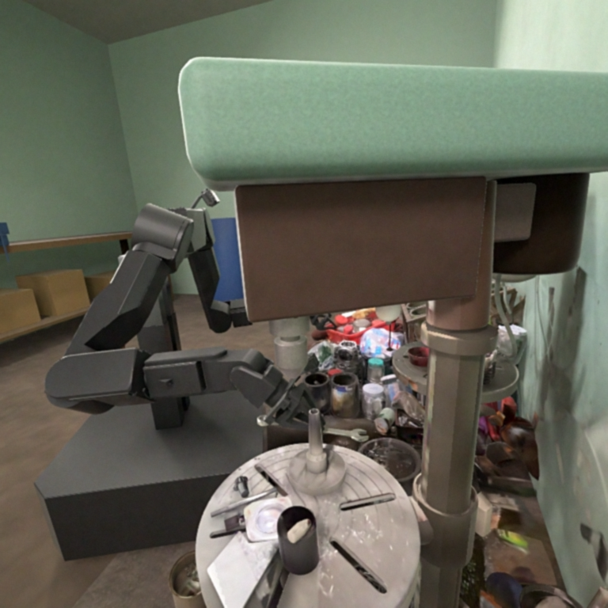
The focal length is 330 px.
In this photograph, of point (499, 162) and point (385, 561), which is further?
point (385, 561)

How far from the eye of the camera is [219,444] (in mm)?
987

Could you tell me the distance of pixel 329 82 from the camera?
29.0cm

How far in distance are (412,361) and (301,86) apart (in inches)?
26.38

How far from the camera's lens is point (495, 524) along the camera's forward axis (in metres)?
0.97

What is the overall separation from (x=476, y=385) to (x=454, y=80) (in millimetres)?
383

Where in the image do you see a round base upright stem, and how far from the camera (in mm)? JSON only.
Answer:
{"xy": [328, 475], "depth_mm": 573}

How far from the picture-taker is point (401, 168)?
1.093ft

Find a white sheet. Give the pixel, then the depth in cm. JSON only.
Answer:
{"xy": [234, 559], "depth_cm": 45.2}

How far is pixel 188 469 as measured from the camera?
0.90 m

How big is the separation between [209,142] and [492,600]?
3.567 feet

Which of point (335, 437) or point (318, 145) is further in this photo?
point (335, 437)

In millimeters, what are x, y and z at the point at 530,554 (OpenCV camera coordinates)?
(576, 637, 847)

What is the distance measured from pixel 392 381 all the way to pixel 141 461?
1.12m

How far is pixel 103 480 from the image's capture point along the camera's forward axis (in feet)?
2.86

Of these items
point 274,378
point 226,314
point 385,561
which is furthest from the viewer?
point 226,314

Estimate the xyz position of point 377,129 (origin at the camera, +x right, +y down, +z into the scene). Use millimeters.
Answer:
(68, -162, 309)

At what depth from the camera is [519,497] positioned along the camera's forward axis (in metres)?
1.05

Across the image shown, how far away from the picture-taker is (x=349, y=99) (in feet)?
0.97
